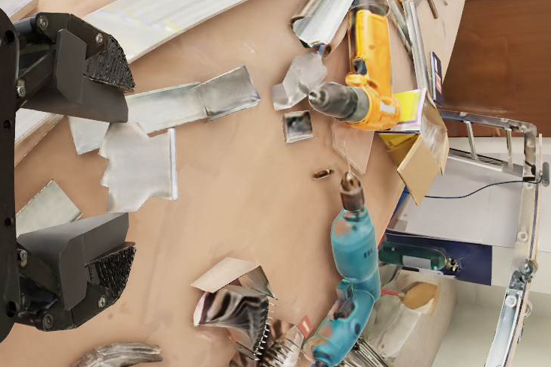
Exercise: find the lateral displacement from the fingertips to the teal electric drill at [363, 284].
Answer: It's 9 inches right.
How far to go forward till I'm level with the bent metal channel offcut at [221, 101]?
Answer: It's 5 inches.
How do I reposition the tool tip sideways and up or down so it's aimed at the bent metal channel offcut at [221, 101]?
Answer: About 2 inches right and 2 inches up.
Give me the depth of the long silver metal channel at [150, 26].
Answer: Close to 9 inches.
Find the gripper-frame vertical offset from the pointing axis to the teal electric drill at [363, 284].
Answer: Jog 7 inches down.
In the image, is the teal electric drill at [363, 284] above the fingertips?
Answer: No.
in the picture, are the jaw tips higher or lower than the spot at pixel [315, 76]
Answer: The jaw tips are lower in the picture.
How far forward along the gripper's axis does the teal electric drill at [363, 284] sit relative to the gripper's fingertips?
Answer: 10 inches.
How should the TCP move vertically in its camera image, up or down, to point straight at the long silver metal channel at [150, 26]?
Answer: Up, toward the long silver metal channel at [150, 26].
